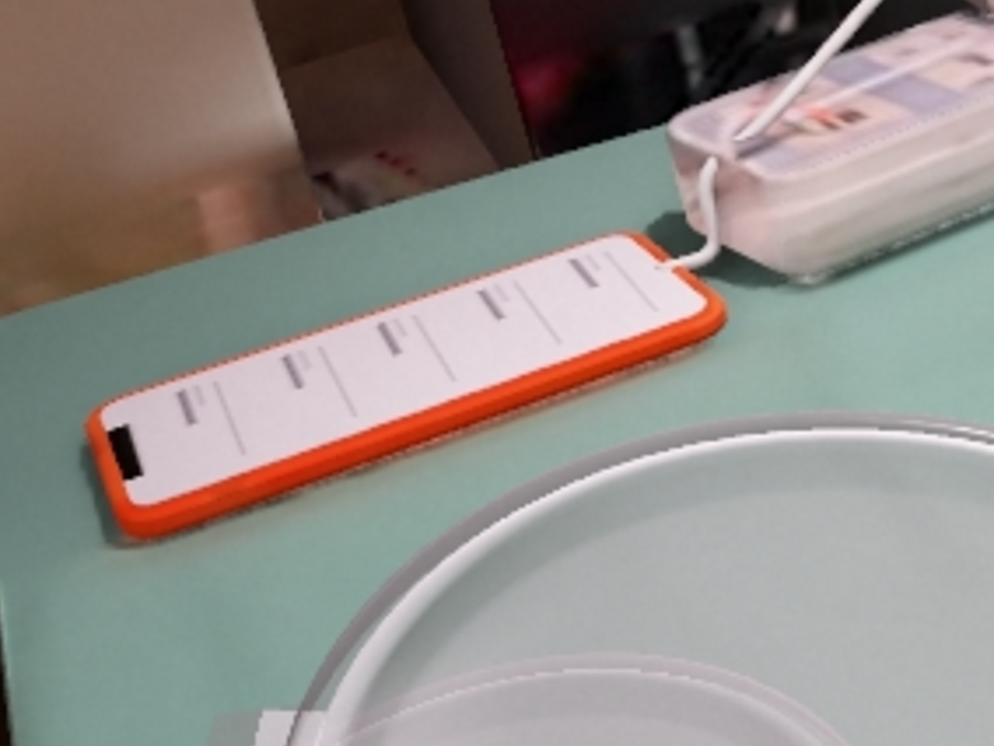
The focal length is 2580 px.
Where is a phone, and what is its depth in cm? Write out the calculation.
Location: (502, 334)
Endpoints: (101, 479), (699, 280)
Size in pixels = √((699 − 101)² + (479 − 280)²) = 630 px
Actual size ≈ 15.2 cm
Distance = focal length × actual size / size in pixels = 2580 × 15.2 / 630 = 62.2 cm
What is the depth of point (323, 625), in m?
0.548
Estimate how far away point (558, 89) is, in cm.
79.8
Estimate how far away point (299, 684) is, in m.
0.528
